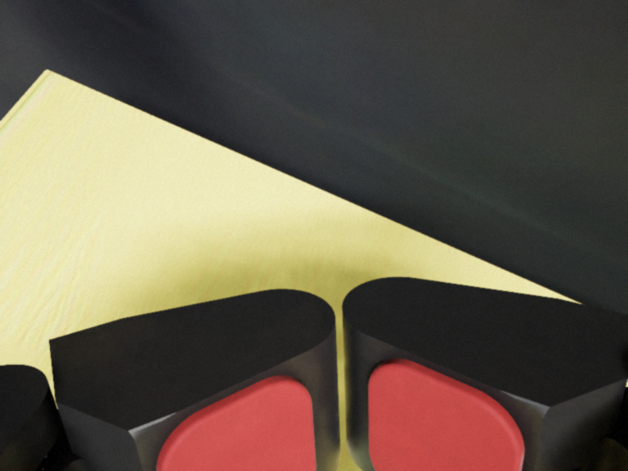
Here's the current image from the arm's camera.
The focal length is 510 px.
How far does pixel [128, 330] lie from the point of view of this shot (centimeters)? 10.5
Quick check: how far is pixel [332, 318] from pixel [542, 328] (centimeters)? 4.1
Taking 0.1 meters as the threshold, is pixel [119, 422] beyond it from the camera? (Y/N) N
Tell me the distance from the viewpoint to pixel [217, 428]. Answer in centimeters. 8.6
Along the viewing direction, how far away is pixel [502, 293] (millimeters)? 110
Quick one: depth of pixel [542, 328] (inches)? 3.9
